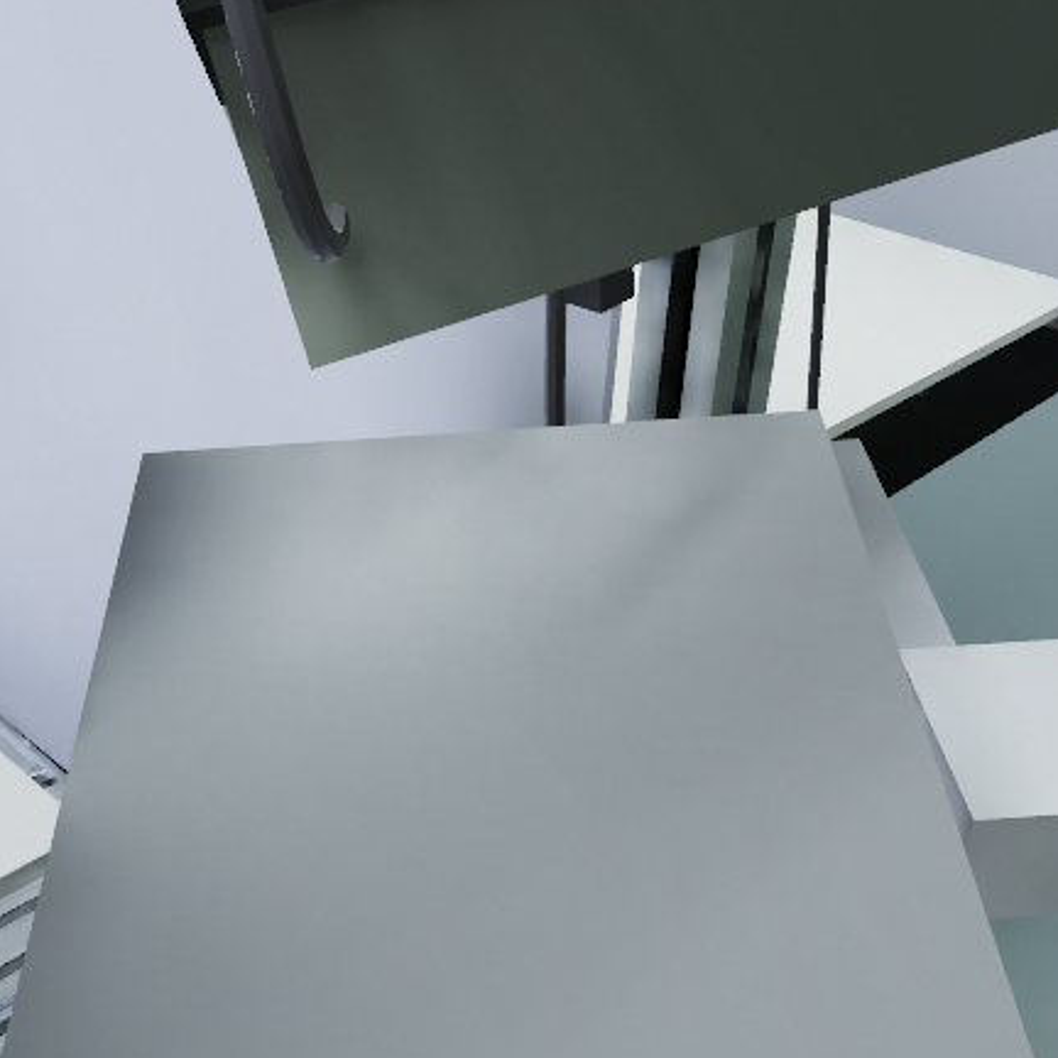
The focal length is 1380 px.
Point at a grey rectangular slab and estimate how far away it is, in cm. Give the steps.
Location: (630, 645)
Edge pixels: (59, 814), (932, 750)
Size in pixels = √((932 - 59)² + (814 - 750)²) = 875 px
Real size ≈ 13.0 cm
Distance = focal length · real size / size in pixels = 1380 · 13.0 / 875 = 20.5 cm
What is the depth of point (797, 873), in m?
0.19
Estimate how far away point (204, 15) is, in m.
0.22
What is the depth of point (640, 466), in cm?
25.6
